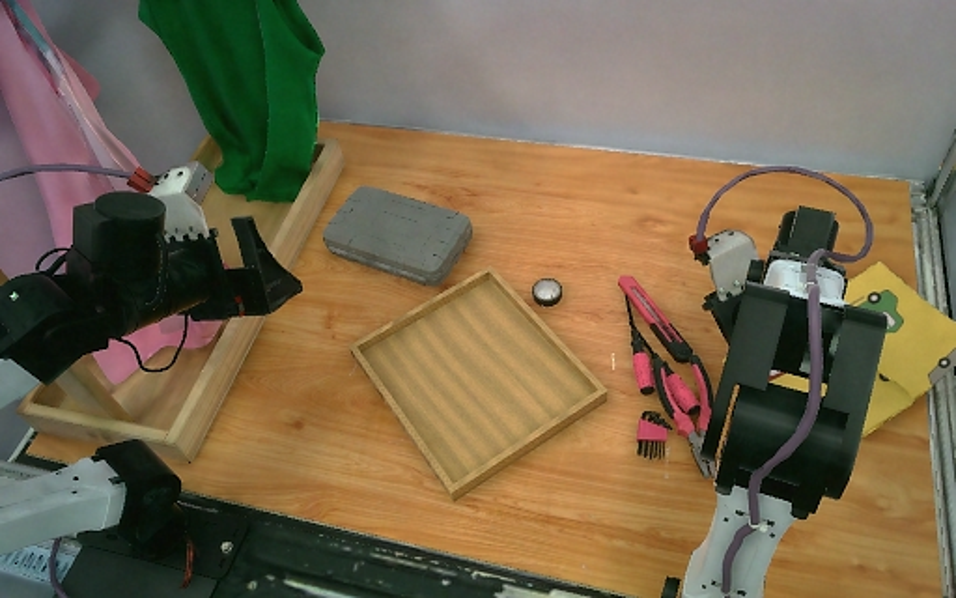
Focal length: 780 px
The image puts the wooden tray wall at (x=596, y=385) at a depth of 38.3 inches.
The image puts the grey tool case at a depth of 44.9 inches.
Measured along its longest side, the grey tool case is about 8.0 inches.
